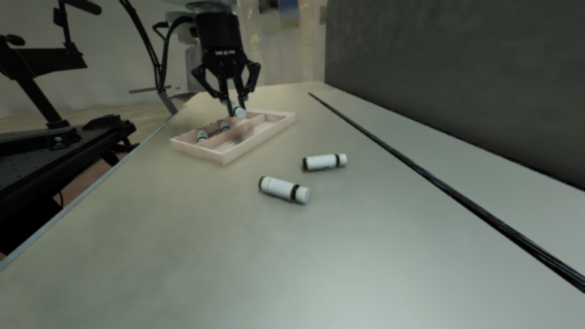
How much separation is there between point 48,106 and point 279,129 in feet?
2.236

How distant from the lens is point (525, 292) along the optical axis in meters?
0.162

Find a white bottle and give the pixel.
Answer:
(287,190)

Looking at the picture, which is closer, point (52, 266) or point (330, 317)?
point (330, 317)

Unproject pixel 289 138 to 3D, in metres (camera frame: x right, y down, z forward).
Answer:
(-0.007, -0.067, 0.473)

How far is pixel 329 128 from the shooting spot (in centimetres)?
51.4

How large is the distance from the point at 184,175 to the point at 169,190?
0.147 feet

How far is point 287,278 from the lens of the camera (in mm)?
184

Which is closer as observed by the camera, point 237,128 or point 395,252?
point 395,252

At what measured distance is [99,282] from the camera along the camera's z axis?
19.2cm

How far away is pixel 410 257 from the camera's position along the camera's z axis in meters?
0.195

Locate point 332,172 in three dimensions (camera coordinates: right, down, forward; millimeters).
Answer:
(72, 14, 334)

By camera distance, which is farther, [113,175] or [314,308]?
[113,175]

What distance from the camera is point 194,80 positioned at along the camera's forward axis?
1.558 meters

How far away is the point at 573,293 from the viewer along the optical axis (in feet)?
0.523

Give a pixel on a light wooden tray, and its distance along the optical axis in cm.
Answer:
[247,129], 52.9 cm

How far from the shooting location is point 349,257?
0.198 meters

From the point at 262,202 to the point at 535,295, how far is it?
0.286 m

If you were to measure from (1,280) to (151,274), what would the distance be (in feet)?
0.538
